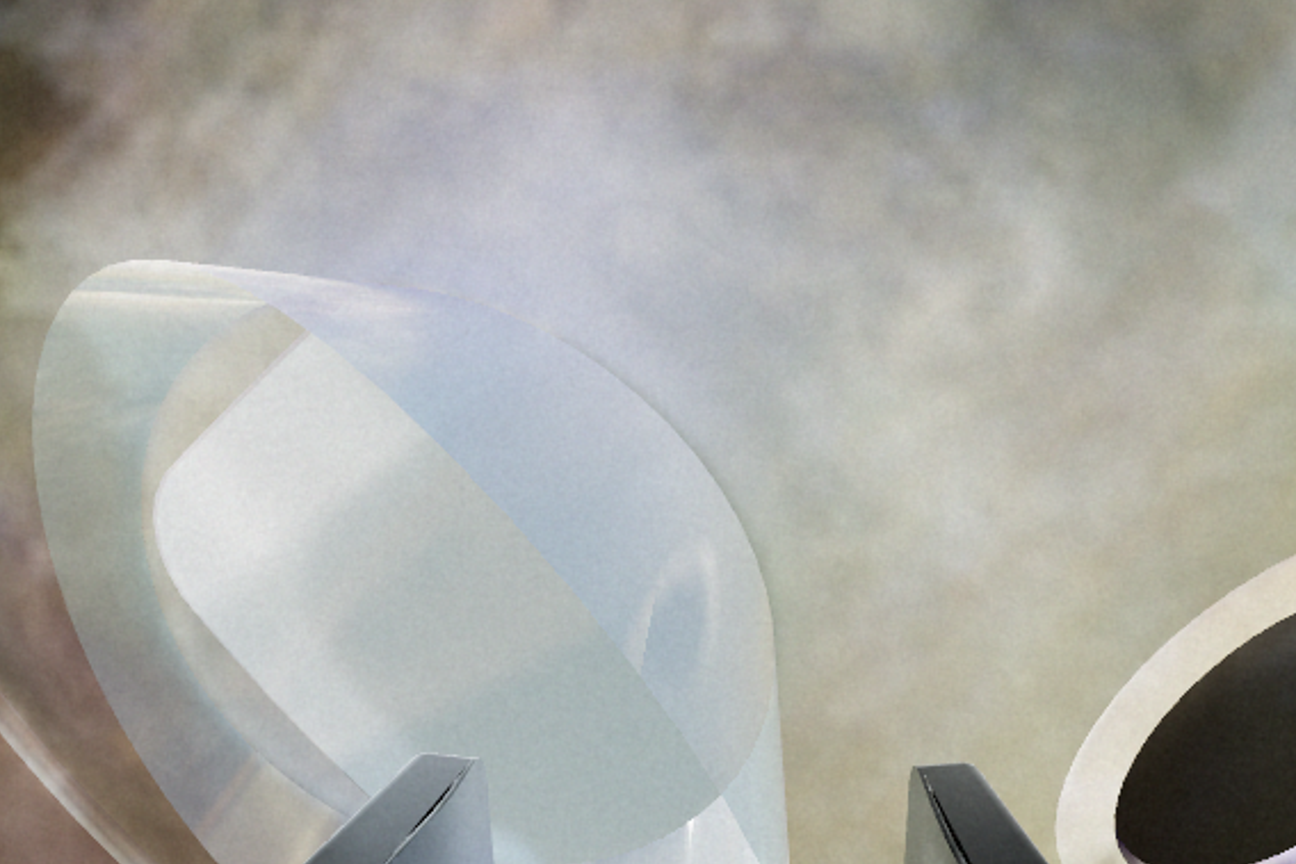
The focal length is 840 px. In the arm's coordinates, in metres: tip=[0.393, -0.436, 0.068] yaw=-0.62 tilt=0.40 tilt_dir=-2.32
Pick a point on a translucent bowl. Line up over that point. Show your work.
Translucent bowl: pixel (446, 525)
Where the gripper would land: (725, 609)
Offset right in the picture: about -0.043 m
Offset up in the picture: about 0.012 m
Picture right, in the arm's axes = (cos(yaw), sin(yaw)) = (cos(-0.62), sin(-0.62)) = (0.814, -0.581)
Picture up, in the arm's axes = (-sin(yaw), cos(yaw)) = (0.581, 0.814)
Move = offset right * picture right + offset up * picture up = -0.043 * (0.814, -0.581) + 0.012 * (0.581, 0.814) = (-0.028, 0.035) m
New position = tip + move = (0.393, -0.436) + (-0.028, 0.035) = (0.365, -0.401) m
Length of the move = sqrt((-0.028)^2 + 0.035^2) = 0.045 m
Lined up before moving (within 0.02 m)? 0.045 >= 0.02, so no
